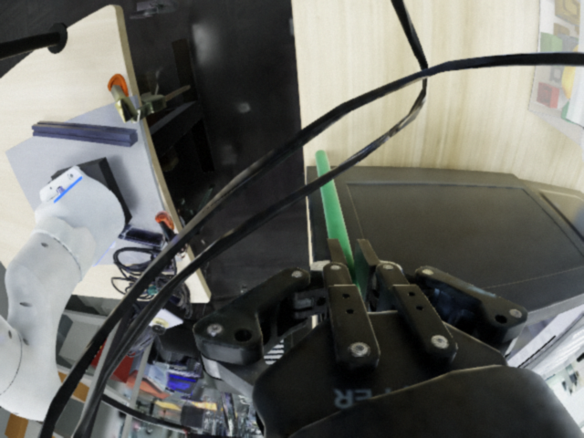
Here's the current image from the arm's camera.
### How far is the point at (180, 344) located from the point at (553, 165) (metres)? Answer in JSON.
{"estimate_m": 1.946}

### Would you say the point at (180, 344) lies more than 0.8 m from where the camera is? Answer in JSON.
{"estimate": true}

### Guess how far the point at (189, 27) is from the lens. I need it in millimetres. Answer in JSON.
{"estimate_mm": 908}

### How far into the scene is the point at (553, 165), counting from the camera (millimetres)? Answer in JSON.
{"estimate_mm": 332}

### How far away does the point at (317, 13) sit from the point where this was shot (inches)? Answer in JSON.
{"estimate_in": 9.3}

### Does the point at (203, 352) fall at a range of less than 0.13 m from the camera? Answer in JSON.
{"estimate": true}

